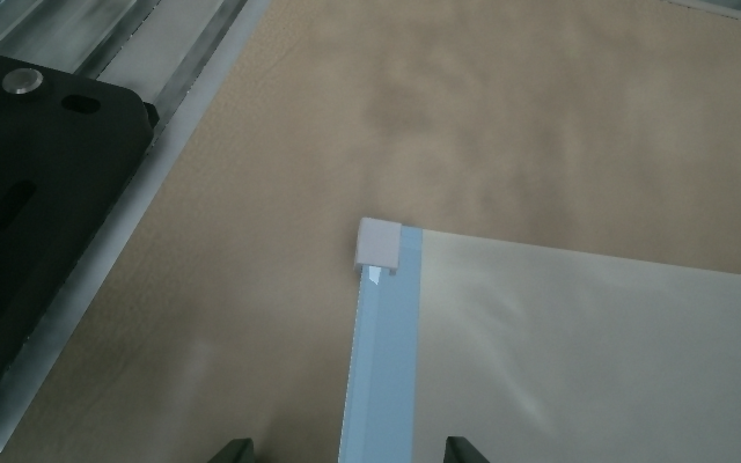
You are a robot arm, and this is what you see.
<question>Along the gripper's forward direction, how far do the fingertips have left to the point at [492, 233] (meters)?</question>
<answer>0.052 meters more.</answer>
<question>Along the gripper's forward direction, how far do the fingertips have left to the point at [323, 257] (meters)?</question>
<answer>0.042 meters more.</answer>
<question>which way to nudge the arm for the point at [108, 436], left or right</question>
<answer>From what I can see, left.</answer>
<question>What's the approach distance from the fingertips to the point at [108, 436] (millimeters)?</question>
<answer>Roughly 7 millimeters.</answer>
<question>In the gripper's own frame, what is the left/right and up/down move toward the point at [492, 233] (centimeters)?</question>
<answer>The gripper should go 4.2 centimeters right and 3.3 centimeters up.</answer>
